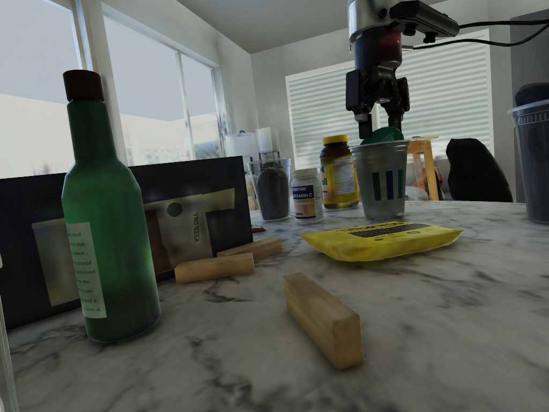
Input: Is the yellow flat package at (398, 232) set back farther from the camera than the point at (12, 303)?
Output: Yes
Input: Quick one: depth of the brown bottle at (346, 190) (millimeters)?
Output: About 659 millimetres
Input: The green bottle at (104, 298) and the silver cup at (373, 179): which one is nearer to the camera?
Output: The green bottle
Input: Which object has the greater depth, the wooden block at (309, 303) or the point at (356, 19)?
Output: The point at (356, 19)
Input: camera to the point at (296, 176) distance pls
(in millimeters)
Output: About 541 millimetres
